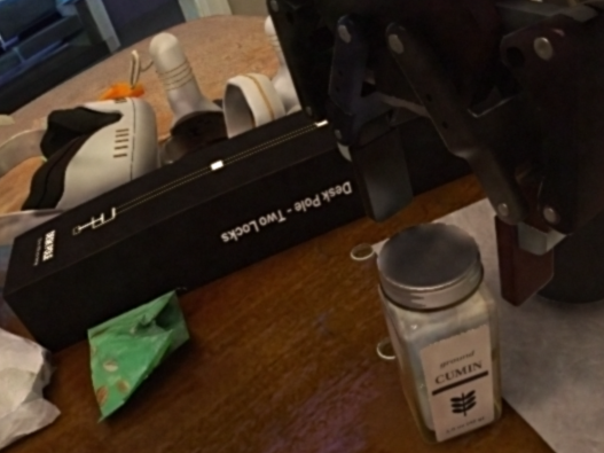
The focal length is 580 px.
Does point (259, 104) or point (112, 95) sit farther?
point (112, 95)

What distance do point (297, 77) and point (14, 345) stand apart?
302 millimetres

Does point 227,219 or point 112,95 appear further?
point 112,95

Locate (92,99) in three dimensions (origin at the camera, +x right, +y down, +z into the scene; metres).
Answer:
(-0.360, -0.224, 0.945)

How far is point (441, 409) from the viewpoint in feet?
0.83

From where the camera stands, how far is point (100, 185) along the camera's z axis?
0.47m

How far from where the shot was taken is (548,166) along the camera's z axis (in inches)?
5.43

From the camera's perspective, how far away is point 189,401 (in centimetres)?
34.1

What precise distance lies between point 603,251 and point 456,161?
17.5 centimetres

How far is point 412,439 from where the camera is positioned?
278mm

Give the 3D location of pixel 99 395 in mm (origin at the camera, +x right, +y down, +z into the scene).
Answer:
(-135, 108, 356)

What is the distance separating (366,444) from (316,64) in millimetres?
187

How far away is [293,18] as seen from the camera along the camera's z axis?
0.21m

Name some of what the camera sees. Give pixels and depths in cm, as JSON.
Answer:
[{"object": "bottle lid", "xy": [453, 254], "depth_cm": 22.5}, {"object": "white vr headset", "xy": [119, 139], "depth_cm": 48.6}]

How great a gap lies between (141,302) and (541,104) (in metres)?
0.35

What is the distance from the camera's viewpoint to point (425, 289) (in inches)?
8.43

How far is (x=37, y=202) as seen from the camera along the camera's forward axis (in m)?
0.46
